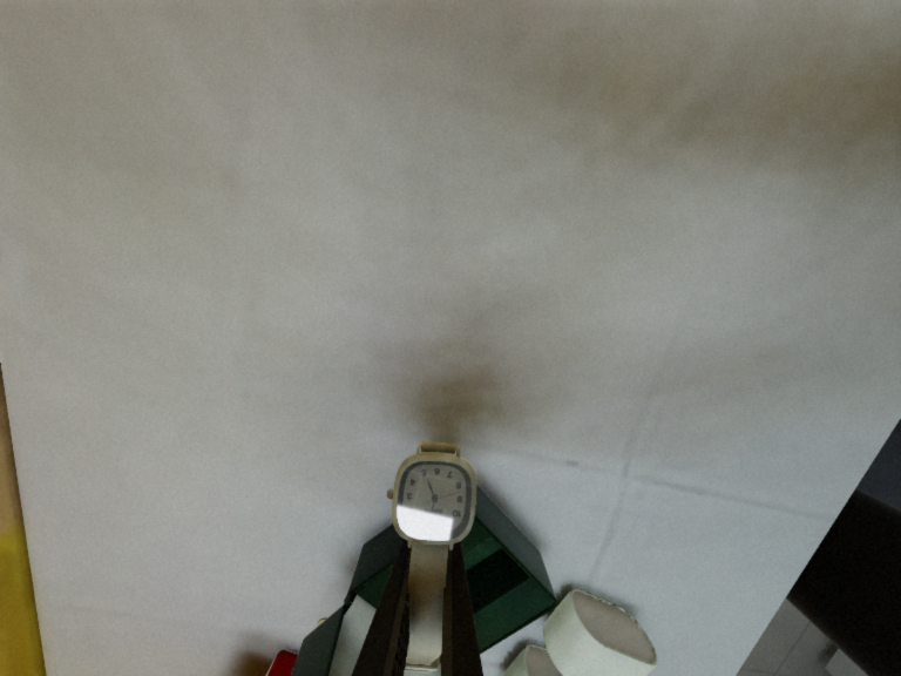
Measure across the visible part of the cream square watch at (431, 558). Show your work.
Actual size: about 9.5 cm
Edge pixels: (431, 442), (431, 672)
Apparent size = 672 - 442 = 230 px
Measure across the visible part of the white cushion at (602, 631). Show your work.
Actual size: about 8.5 cm
Edge pixels: (543, 631), (644, 631)
Apparent size = 644 - 543 = 101 px
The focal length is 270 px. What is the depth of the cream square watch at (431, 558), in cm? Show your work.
Depth = focal length * actual size / apparent size = 270 * 9.5 / 230 = 11.2 cm
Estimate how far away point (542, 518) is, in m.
0.219
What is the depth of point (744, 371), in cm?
19.5
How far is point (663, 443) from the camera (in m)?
0.206
